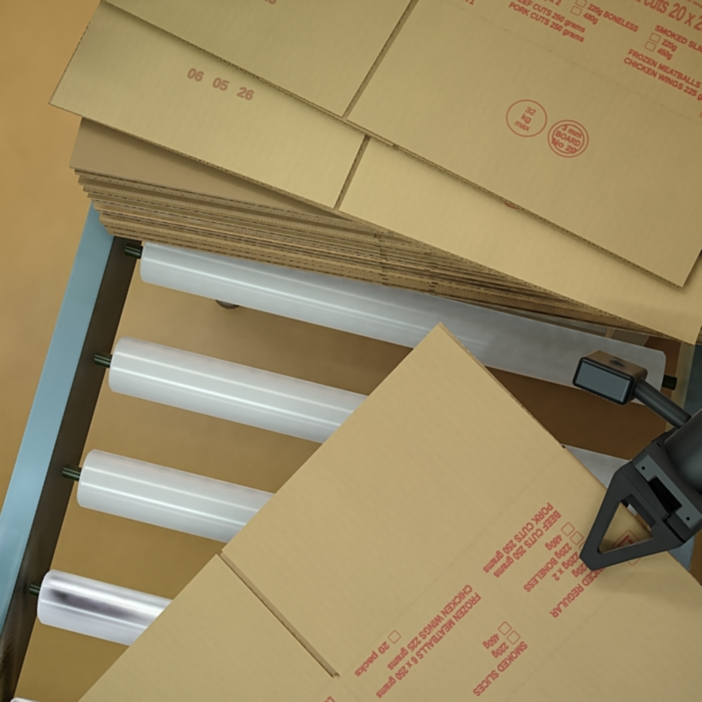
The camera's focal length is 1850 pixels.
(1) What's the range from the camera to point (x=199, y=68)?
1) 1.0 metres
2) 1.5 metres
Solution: 2) 1.5 metres
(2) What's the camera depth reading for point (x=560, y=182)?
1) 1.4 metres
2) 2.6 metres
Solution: 1) 1.4 metres
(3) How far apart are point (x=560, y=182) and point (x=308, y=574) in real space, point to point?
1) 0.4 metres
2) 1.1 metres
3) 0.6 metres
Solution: 1) 0.4 metres
